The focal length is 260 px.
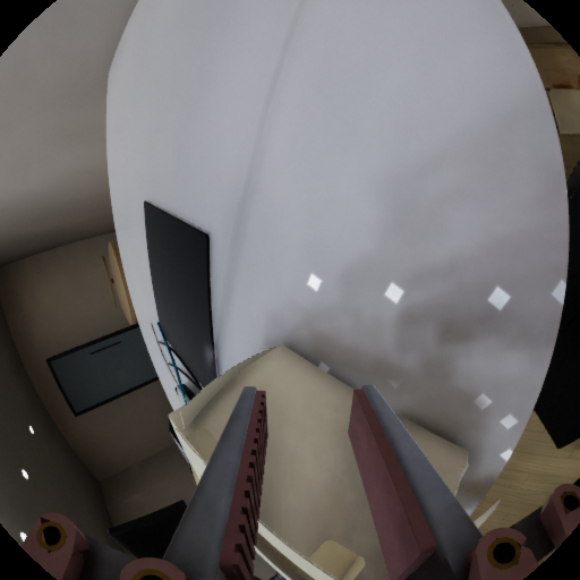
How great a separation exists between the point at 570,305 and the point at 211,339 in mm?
698

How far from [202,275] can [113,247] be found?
5.641ft

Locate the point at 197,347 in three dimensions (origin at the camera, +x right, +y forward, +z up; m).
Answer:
(-0.105, 0.273, -0.065)

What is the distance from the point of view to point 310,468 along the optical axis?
86mm

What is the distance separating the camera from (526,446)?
25.26 inches

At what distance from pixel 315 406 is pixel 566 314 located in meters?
0.640

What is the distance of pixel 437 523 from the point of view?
0.082 ft

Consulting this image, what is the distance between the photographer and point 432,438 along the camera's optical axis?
0.095 meters

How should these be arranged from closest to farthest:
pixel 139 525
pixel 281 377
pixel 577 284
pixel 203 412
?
pixel 203 412 → pixel 281 377 → pixel 577 284 → pixel 139 525

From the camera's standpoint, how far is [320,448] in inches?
3.75

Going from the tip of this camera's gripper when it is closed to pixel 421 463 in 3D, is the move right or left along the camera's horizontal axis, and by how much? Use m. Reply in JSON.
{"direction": "right", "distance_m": 0.021}

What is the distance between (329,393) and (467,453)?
0.263 feet

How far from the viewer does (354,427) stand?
0.072 meters

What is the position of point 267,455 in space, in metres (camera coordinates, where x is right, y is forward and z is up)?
(-0.009, 0.091, -0.069)

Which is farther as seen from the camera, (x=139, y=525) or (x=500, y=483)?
(x=500, y=483)

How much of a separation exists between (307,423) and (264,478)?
0.035 m

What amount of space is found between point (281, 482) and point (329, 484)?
1.8 cm

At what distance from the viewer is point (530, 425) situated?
63.0cm

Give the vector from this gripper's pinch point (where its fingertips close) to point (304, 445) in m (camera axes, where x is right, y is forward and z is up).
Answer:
(0.000, 0.020, -0.026)

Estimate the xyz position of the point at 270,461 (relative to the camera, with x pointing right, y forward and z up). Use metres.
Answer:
(-0.008, 0.088, -0.070)

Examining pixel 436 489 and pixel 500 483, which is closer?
pixel 436 489

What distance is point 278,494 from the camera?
2.92 inches

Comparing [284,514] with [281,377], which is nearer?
[284,514]

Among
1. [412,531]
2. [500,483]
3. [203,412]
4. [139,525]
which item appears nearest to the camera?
[412,531]

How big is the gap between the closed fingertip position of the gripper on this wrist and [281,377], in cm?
6.0

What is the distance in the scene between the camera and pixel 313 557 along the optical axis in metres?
0.114

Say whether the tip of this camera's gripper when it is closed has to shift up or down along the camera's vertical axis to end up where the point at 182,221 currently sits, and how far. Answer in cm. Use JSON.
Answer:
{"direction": "up", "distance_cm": 10.3}
